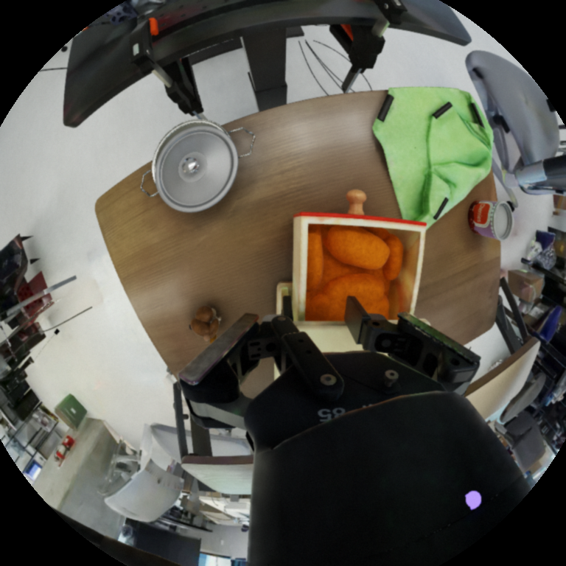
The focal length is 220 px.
The estimated depth of the green cloth seen at column 440, row 136 from the camera is 202 mm.
Relative to the camera, the silver pot seen at column 197, row 121 sits at a depth of 185 mm.
Of the two, the silver lid seen at column 199, row 157 and the surface at column 243, row 312, the farther is the surface at column 243, row 312.
Depth-wise, of the can seen at column 484, row 214 and the surface at column 414, row 371, the nearer is the surface at column 414, row 371.
From the lens, the surface at column 209, row 122 is about 186 mm away.
In this photo, of the surface at column 402, row 304 and the surface at column 196, row 328, the one closer to the camera is the surface at column 402, row 304.
The camera is separated from the surface at column 255, row 273 by 274 mm.
From the can seen at column 484, row 214 to the silver lid seen at column 199, row 157 it is 371 mm.
